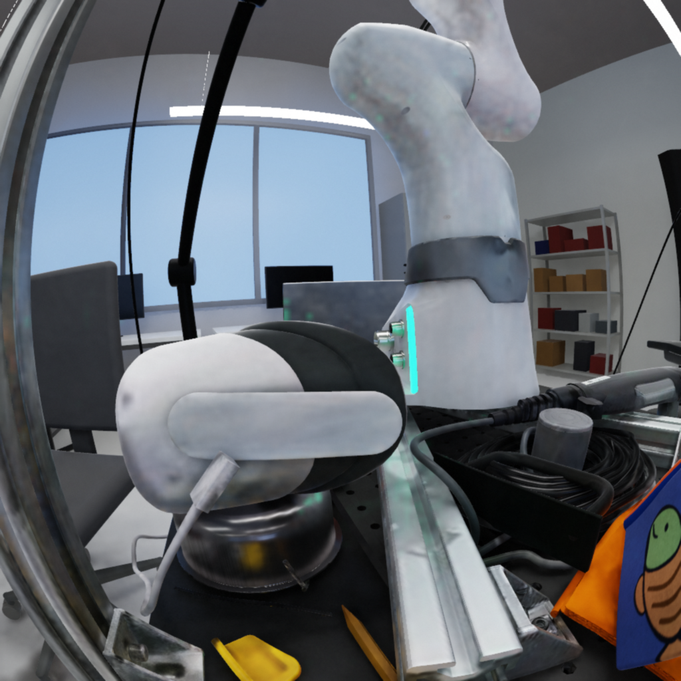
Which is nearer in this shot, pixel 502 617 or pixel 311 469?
pixel 502 617

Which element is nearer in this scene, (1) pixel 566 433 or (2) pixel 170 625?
(2) pixel 170 625

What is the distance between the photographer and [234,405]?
0.129m

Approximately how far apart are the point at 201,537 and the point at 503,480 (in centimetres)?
16.9

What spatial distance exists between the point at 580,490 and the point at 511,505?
0.051 m

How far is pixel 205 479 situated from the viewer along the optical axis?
0.388 ft

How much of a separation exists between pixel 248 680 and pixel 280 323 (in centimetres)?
17.2

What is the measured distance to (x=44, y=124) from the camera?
0.077m

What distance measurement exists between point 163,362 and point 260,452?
0.063m

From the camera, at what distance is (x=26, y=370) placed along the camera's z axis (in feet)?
0.269

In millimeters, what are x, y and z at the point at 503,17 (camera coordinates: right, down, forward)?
(169, -335, 213)

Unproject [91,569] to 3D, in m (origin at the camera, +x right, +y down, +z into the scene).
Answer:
(-0.102, 0.094, 0.091)

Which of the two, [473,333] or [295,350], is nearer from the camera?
[295,350]

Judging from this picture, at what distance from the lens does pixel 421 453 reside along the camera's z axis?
0.595 feet

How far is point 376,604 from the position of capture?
5.83 inches

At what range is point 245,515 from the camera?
0.547 feet

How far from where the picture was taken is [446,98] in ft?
0.775
